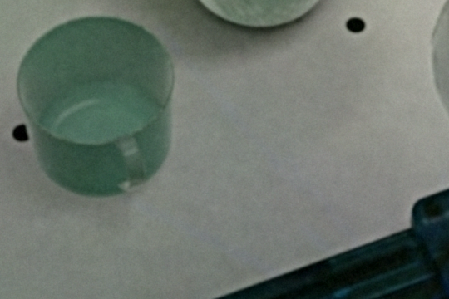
how wide is the green cup located at (76, 75), more than 0.96 feet?

No

